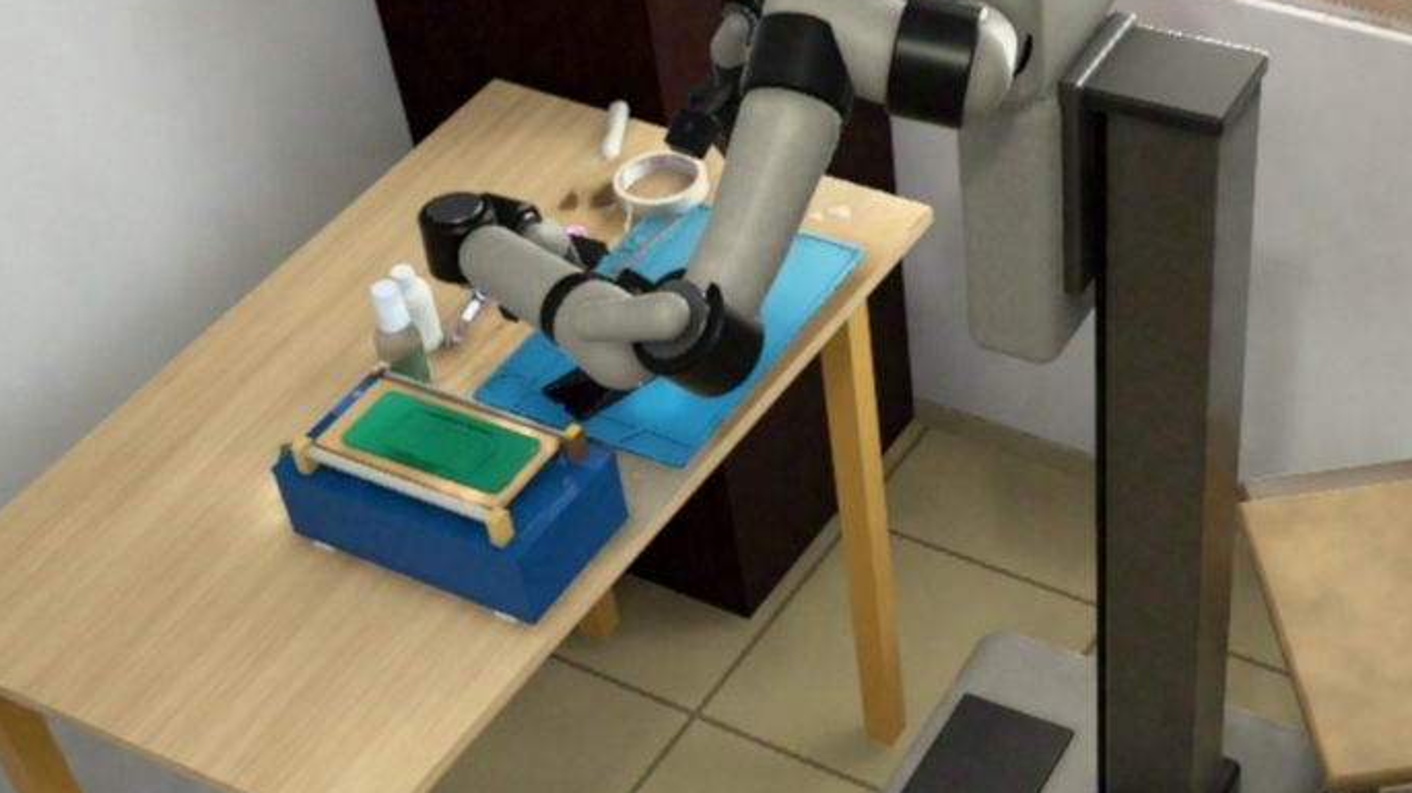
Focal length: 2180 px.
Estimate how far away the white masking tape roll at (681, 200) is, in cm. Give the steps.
Physical size ≈ 10.1 cm
Edge pixels: (614, 184), (707, 184)
Size in pixels = 707 - 614 = 93 px
Distance = focal length · physical size / size in pixels = 2180 · 10.1 / 93 = 236.8 cm
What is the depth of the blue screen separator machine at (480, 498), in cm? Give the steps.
Physical size ≈ 29.2 cm
Edge pixels: (309, 431), (603, 546)
Size in pixels = √((603 - 309)² + (546 - 431)²) = 316 px
Distance = focal length · physical size / size in pixels = 2180 · 29.2 / 316 = 201.4 cm
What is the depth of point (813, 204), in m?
2.332
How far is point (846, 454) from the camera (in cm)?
252.8
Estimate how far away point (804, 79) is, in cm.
165.7
